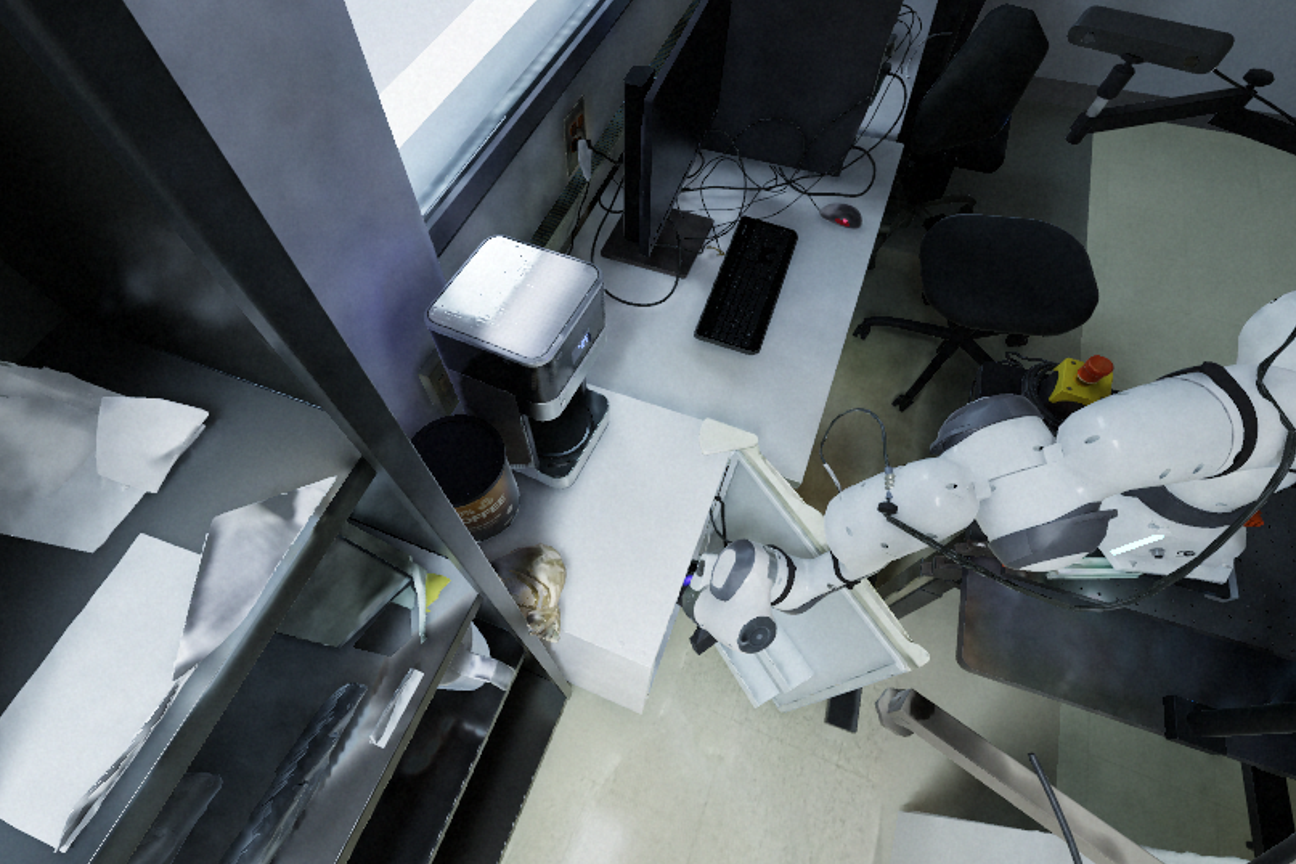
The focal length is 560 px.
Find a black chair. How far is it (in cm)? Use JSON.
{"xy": [975, 283], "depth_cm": 170.4}
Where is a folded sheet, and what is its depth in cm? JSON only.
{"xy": [169, 598], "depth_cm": 33.5}
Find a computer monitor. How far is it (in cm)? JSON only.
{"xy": [683, 97], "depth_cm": 112.8}
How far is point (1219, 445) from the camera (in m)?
0.546
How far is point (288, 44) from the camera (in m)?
0.545
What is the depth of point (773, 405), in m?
1.261
